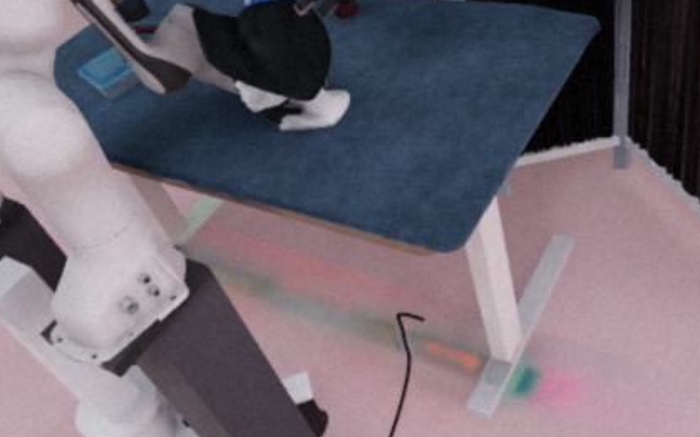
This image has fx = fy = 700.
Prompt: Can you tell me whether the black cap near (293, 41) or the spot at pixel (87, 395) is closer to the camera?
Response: The black cap near (293, 41)

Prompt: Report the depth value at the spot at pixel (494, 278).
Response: 1.48 m

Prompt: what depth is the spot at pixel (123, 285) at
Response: 1.05 m

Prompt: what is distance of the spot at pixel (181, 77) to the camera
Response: 1.34 m

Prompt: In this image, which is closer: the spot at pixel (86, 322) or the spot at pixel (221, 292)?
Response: The spot at pixel (86, 322)

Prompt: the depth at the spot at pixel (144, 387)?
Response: 1.51 m

